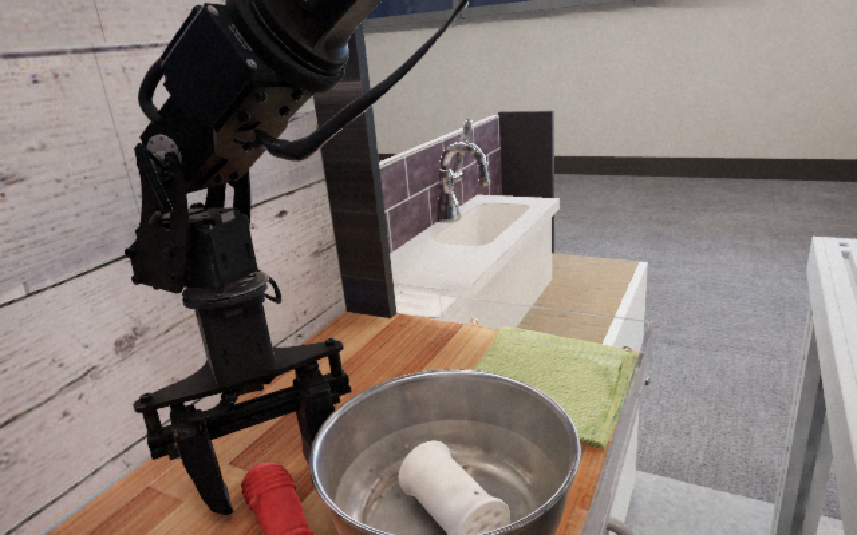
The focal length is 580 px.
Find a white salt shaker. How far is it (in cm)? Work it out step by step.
Location: (466, 515)
Edge pixels: (432, 516), (470, 476)
Size in pixels = sqrt((470 - 432)**2 + (516 - 476)**2) = 55 px
True size ~ 2.5 cm
Distance from the camera = focal length * true size / size in pixels = 580 * 2.5 / 55 = 26.4 cm
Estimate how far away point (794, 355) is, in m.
1.394
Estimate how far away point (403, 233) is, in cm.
66.6
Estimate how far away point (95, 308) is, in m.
0.308
